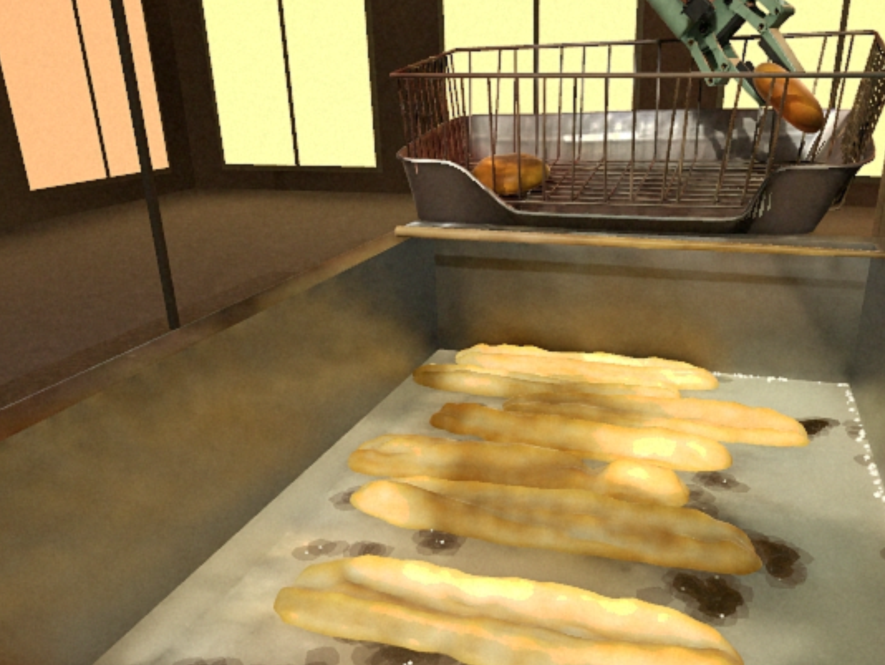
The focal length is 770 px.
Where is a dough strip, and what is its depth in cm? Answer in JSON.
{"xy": [443, 609], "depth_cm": 45.1}
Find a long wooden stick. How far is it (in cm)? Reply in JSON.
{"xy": [710, 246], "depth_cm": 71.1}
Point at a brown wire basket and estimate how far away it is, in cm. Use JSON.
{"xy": [860, 138], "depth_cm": 76.5}
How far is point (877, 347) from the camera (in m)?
0.667
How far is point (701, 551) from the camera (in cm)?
50.1
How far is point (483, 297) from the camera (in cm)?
86.7
